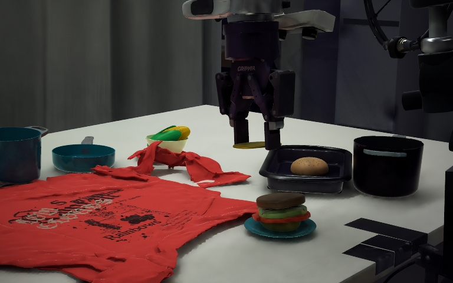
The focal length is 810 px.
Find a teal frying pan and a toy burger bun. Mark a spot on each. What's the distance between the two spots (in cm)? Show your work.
Teal frying pan: pixel (73, 160), depth ≈ 141.7 cm
Toy burger bun: pixel (311, 164), depth ≈ 144.0 cm
Offset in the image plane ≈ 41.8 cm
Depth offset = 144.0 - 141.7 = 2.3 cm
Total distance = √(offset in the image plane² + depth offset²) = √(41.8² + 2.3²) = 41.9 cm
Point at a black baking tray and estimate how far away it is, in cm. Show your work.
Position in the image: (281, 180)
Edge pixels: (261, 166), (351, 171)
Size in pixels = √((351 - 261)² + (171 - 166)²) = 90 px
True size ≈ 15.1 cm
Depth = focal length × true size / size in pixels = 810 × 15.1 / 90 = 135.9 cm
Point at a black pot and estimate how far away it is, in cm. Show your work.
Position in the image: (394, 164)
Edge pixels: (353, 166), (421, 166)
Size in pixels = 421 - 353 = 68 px
True size ≈ 10.9 cm
Depth = focal length × true size / size in pixels = 810 × 10.9 / 68 = 129.8 cm
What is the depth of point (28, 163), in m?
1.322
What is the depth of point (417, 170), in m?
1.321
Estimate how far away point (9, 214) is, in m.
1.174
